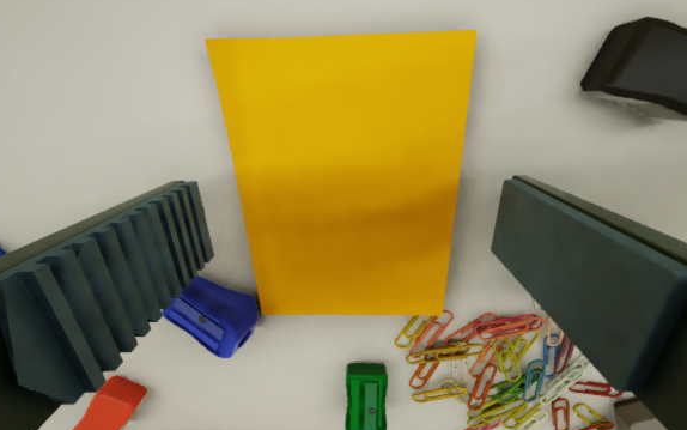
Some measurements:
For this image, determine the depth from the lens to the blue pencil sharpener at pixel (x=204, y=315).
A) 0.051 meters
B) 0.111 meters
B) 0.111 meters
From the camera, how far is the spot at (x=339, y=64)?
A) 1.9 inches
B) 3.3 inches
B) 3.3 inches
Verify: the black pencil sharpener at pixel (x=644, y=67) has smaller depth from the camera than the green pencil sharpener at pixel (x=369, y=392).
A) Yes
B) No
A) Yes
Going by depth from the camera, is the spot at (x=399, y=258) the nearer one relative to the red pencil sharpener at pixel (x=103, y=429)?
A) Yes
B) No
A) Yes
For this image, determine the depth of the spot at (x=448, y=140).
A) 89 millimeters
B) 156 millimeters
A) 89 millimeters
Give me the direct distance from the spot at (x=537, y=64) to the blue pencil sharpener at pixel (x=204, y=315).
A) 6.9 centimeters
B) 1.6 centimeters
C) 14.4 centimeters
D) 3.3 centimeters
C) 14.4 centimeters
